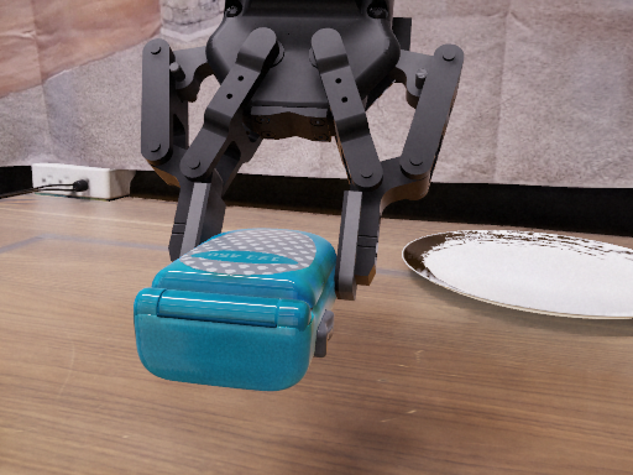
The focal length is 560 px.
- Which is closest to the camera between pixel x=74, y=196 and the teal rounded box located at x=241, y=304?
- From the camera's viewpoint, the closer of pixel x=74, y=196 and the teal rounded box located at x=241, y=304 is the teal rounded box located at x=241, y=304.
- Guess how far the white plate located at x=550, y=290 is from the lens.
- The camera sees the white plate located at x=550, y=290 at a depth of 496mm.
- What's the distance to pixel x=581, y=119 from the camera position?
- Looking through the camera, pixel x=581, y=119 is about 661mm away.
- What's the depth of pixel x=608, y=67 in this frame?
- The camera depth at pixel x=608, y=67 is 642mm.
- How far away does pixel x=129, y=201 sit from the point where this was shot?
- The distance from the camera to pixel x=129, y=201 comes out to 854mm.
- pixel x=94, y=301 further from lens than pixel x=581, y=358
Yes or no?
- Yes
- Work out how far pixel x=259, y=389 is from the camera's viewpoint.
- Pixel x=259, y=389 has a depth from the camera of 158mm.
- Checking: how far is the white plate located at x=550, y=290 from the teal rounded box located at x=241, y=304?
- The segment joining the white plate located at x=550, y=290 and the teal rounded box located at x=241, y=304 has a length of 411mm.
